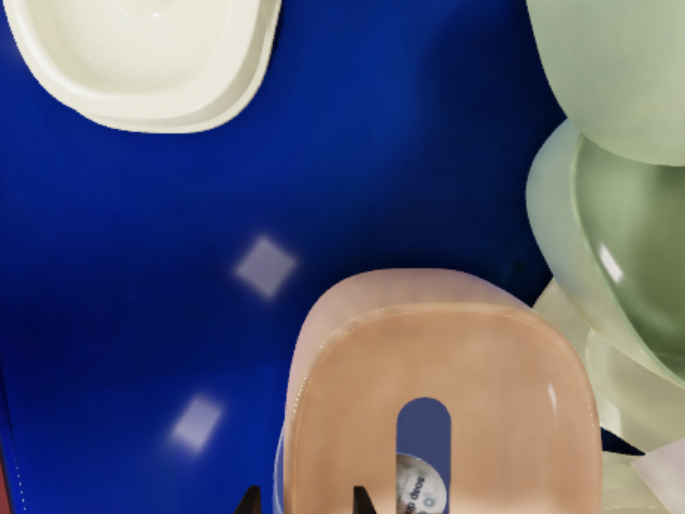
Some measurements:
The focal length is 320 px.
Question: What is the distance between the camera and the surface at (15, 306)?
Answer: Looks like 14 centimetres.

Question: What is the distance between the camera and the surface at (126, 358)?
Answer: Looks like 14 centimetres.

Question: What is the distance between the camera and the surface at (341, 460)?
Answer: Looks like 11 centimetres.

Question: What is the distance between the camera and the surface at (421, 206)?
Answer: Looks like 12 centimetres.

